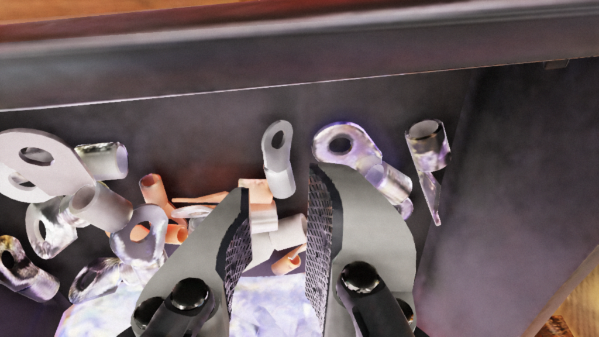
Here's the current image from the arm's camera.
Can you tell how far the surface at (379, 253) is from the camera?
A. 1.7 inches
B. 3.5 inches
B. 3.5 inches
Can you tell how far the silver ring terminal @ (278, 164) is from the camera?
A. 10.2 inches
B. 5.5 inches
B. 5.5 inches
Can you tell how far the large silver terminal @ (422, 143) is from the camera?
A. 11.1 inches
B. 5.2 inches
B. 5.2 inches
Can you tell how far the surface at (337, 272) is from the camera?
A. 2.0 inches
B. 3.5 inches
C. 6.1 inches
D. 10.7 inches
B. 3.5 inches
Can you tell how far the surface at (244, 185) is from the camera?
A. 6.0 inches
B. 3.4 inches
A. 6.0 inches
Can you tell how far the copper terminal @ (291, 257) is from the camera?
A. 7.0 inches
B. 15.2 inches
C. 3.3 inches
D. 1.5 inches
A. 7.0 inches
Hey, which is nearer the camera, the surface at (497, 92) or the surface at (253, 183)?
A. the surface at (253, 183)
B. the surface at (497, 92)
B. the surface at (497, 92)
